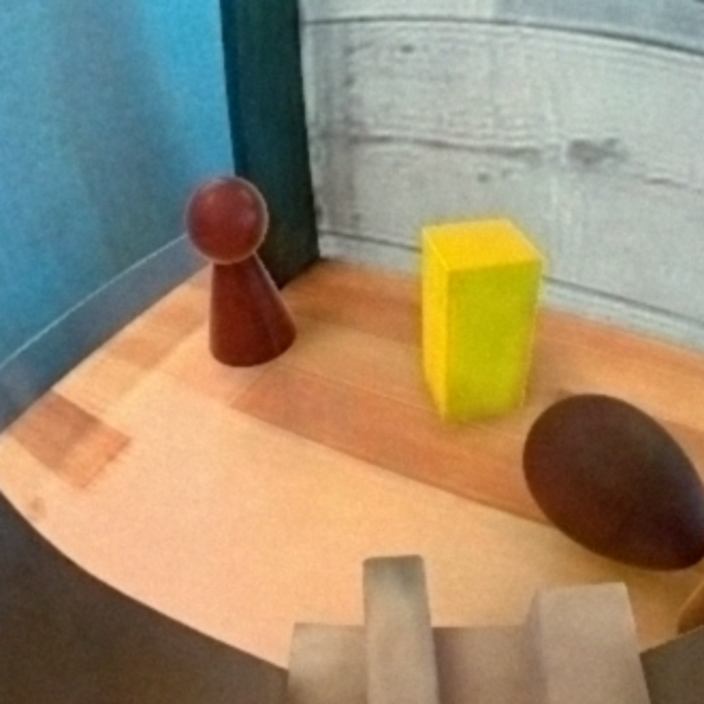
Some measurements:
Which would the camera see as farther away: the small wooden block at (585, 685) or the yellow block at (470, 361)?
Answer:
The yellow block, I'd say.
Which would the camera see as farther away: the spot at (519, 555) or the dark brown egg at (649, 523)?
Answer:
The spot at (519, 555), I'd say.
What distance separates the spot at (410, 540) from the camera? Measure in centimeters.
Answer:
Its depth is about 14.2 cm.
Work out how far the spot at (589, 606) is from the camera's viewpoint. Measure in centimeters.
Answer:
Around 6.8 cm.
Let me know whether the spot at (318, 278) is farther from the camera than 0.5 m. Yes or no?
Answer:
No.
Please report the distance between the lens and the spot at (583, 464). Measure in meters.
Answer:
Its depth is about 0.114 m.
